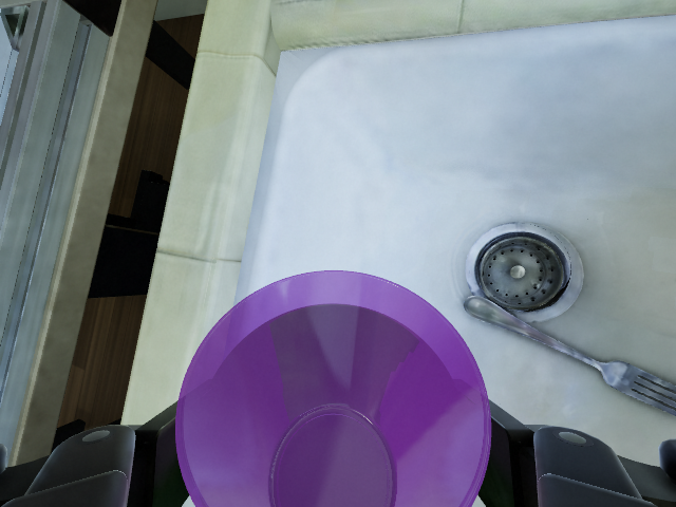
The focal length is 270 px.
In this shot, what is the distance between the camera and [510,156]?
11.36 inches

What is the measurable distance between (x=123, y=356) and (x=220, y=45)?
178.1 cm

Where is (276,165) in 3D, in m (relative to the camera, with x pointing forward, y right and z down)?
(0.221, -0.050, -0.072)

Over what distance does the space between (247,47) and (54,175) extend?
199 mm

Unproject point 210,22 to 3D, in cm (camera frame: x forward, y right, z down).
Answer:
(21.2, -9.9, -18.0)

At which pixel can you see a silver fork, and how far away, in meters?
[622,375], 0.264 meters

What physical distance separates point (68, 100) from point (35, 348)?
221 millimetres

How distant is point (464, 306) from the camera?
1.035 ft

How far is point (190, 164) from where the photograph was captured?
207 millimetres

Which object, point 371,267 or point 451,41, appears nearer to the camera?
point 451,41

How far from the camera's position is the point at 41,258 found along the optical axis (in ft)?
0.77

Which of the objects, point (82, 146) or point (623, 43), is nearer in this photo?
point (623, 43)

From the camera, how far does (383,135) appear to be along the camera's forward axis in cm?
29.6

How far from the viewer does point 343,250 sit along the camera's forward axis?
341 millimetres

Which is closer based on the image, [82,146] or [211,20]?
[211,20]

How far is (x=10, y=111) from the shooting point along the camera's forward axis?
22.0 cm

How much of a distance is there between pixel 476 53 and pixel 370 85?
82 mm

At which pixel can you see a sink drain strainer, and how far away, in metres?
(523, 269), 0.308 metres

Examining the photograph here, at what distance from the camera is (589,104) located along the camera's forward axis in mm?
206
